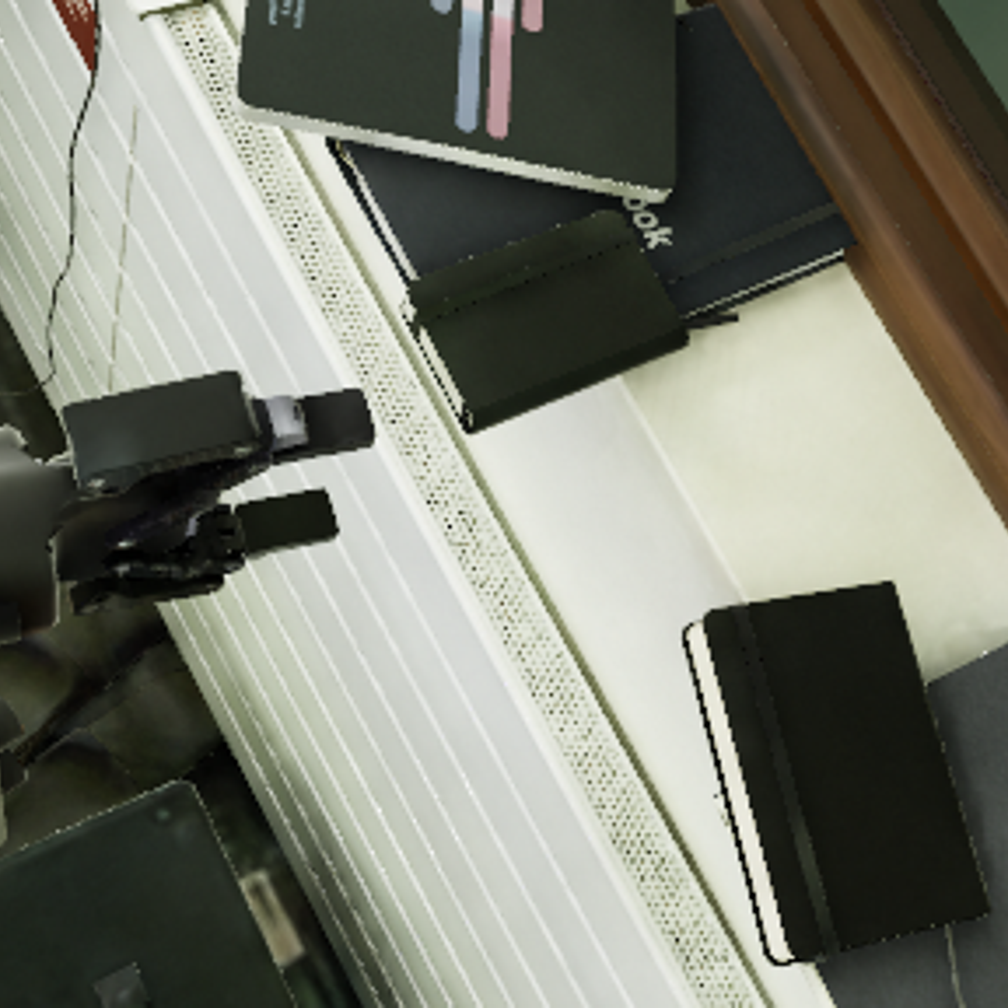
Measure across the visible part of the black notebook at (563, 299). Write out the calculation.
Actual size: about 7.0 cm
Endpoints: (538, 235), (598, 384)
Size in the image = sqrt((598 - 538)^2 + (384 - 235)^2) = 161 px
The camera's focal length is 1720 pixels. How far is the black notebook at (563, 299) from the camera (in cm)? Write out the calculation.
Depth = focal length * actual size / size in the image = 1720 * 7.0 / 161 = 74.8 cm
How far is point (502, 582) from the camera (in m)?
0.904
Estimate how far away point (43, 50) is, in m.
1.150
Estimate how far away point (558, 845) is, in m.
0.910
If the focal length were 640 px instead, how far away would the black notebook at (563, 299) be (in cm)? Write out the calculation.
Depth = focal length * actual size / size in the image = 640 * 7.0 / 161 = 27.8 cm
